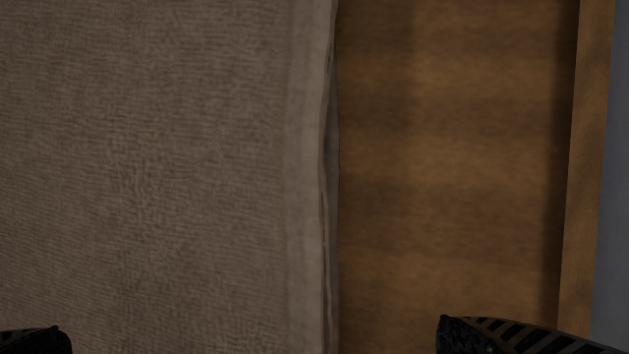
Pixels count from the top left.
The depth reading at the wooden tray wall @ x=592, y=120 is 162 millimeters.
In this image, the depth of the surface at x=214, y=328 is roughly 218 millimeters.
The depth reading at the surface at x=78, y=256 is 234 millimeters.
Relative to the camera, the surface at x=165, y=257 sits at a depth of 217 millimeters.
